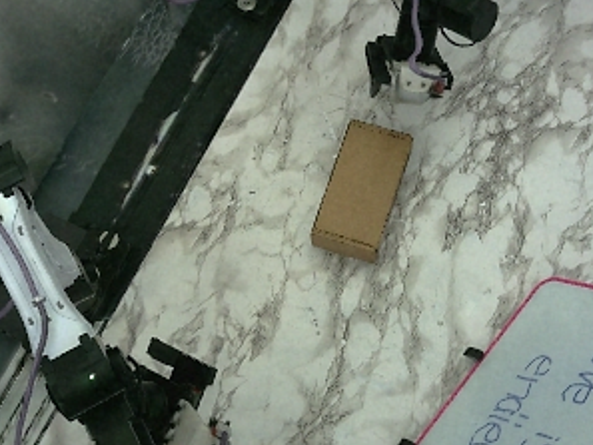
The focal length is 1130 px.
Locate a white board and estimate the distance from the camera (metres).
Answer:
(558, 410), 1.355 metres

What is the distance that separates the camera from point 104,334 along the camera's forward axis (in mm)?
1587

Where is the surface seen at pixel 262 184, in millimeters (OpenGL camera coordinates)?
(-50, 55, -1650)

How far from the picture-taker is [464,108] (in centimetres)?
167.0

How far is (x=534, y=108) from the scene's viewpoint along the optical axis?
65.44 inches

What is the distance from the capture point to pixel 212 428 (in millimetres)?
1257

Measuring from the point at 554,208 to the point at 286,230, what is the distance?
14.87 inches

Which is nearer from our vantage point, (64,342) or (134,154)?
(64,342)

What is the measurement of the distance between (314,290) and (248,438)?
224 millimetres

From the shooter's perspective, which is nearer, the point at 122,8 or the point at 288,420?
the point at 288,420

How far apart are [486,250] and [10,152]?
27.62 inches

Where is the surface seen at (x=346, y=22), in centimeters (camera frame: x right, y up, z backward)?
(7.6, 30.6, -173.3)

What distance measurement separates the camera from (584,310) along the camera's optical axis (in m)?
1.451

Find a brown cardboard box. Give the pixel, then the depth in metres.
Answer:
(372,162), 1.595 metres

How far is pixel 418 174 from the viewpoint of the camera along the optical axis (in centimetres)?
163.9

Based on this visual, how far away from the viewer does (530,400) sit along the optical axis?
1.398 m

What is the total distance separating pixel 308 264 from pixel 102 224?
0.307 m

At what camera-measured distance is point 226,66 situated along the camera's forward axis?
171.9 centimetres

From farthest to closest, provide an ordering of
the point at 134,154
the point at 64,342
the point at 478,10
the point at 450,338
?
the point at 134,154 > the point at 450,338 > the point at 478,10 > the point at 64,342
